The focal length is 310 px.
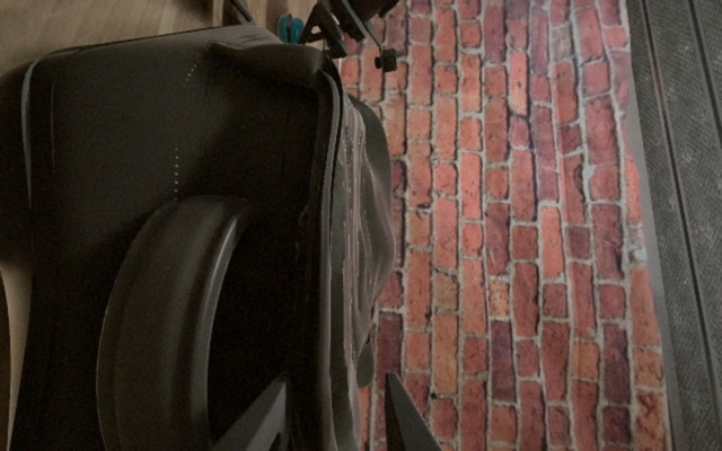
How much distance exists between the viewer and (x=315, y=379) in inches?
3.45

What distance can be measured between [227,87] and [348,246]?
0.076 metres

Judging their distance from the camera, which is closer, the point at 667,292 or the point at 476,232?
the point at 476,232

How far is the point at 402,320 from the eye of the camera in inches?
30.35

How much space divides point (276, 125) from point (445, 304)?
742mm

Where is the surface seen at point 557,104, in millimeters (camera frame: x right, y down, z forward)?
(555, -342, 872)

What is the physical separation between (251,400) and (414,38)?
1.017 m

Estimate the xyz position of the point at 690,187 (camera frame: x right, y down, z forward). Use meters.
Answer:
(1.456, -0.167, 1.366)

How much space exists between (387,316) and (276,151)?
0.712 meters

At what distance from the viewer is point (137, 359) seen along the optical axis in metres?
0.077

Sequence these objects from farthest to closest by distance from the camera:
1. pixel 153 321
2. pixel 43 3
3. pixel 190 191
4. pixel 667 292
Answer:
pixel 667 292, pixel 43 3, pixel 190 191, pixel 153 321

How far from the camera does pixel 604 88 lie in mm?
894

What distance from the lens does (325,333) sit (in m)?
0.092

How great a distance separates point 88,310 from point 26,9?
128 millimetres

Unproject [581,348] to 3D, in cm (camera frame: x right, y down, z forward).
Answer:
(54.6, 30.6, 76.6)

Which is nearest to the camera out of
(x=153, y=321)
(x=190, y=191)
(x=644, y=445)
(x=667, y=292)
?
(x=153, y=321)

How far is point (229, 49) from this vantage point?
112 millimetres

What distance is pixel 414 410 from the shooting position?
73 mm

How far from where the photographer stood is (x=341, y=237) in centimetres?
11.1

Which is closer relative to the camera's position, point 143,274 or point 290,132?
point 143,274

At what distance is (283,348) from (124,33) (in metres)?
0.192

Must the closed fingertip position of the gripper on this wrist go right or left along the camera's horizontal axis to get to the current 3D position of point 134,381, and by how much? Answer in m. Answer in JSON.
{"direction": "left", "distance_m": 0.049}

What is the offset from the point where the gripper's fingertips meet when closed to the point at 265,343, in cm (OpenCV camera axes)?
(-3.0, -0.5, 2.3)

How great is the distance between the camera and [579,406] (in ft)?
2.472

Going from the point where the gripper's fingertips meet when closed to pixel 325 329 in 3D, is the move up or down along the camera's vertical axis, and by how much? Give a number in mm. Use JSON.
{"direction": "up", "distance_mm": 20}

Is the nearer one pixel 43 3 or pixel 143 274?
pixel 143 274

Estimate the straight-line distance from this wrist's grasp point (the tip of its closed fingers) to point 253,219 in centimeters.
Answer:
6.0
